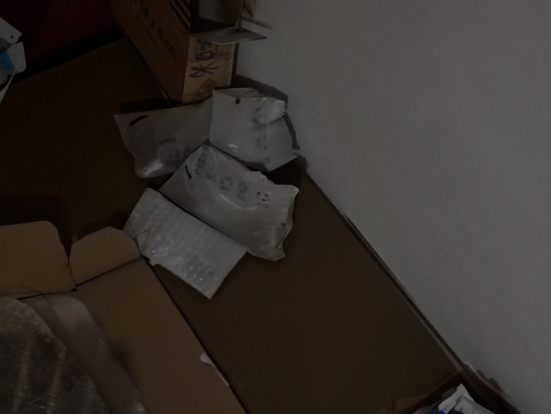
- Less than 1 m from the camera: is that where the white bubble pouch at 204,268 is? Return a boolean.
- False
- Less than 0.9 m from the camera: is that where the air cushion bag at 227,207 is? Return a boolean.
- False
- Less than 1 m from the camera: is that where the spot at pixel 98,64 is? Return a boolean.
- False
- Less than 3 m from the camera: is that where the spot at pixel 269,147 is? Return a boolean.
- True
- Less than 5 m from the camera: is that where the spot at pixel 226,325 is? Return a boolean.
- True
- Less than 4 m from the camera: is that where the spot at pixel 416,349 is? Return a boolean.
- True
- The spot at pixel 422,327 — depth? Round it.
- 1.9 m
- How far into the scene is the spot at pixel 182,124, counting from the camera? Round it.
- 2.0 m
